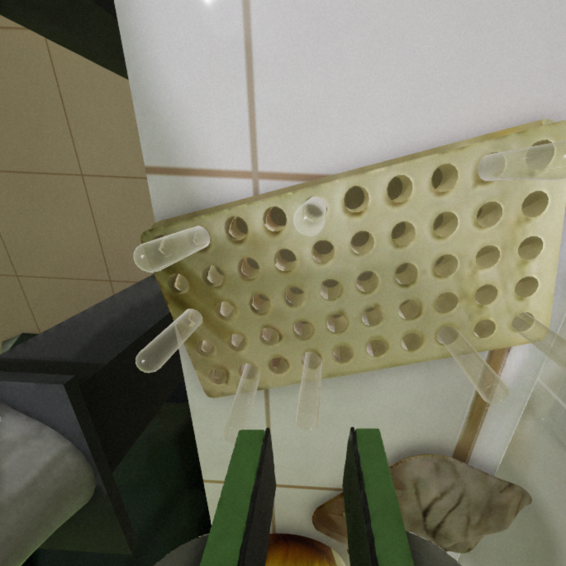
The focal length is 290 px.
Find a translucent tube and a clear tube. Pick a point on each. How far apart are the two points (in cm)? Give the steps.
Translucent tube: pixel (529, 160), depth ≈ 10.1 cm
Clear tube: pixel (305, 412), depth ≈ 13.5 cm
Gap across the image ≈ 12.7 cm
Depth gap = 13.5 − 10.1 = 3.4 cm
Distance = √(gap across the image² + depth gap²) = √(12.7² + 3.4²) = 13.1 cm
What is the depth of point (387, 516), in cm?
6.1
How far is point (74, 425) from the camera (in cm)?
24.8
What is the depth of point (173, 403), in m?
0.962
